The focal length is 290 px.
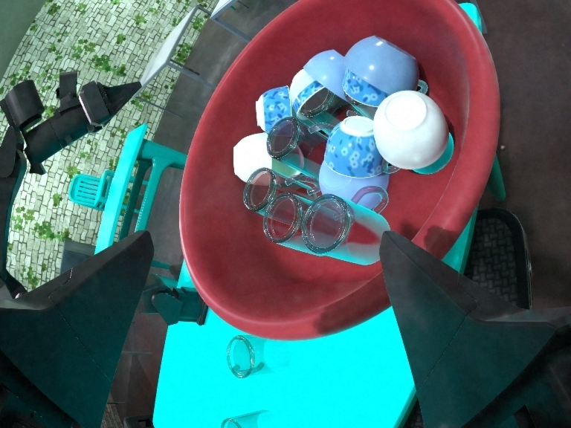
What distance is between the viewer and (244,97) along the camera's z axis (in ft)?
1.44

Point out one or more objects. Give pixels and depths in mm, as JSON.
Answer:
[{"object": "clear glass mug", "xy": [343, 237], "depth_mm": 264}, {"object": "blue patterned bowl", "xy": [360, 151], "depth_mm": 302}, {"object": "light blue bowl", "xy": [366, 55], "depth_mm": 265}, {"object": "white bowl", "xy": [424, 128], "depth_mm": 233}]

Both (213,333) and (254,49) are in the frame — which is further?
(213,333)

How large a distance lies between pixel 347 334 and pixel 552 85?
3.657 feet

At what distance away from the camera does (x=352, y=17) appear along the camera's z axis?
30.6 centimetres

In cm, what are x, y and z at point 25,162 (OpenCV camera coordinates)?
(-42.0, -8.4, 33.0)

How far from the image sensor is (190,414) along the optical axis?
0.53 metres

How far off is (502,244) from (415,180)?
0.943 feet

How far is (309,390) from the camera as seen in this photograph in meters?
0.34

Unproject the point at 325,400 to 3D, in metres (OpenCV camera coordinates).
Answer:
(0.052, 0.245, 0.322)

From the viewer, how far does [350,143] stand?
0.30 m

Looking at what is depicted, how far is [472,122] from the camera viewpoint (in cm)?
14.0

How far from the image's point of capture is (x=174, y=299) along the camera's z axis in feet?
1.62

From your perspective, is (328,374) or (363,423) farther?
(328,374)

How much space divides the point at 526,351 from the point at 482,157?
5.21 inches

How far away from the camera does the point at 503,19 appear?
0.80 metres

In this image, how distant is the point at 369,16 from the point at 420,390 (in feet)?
1.22
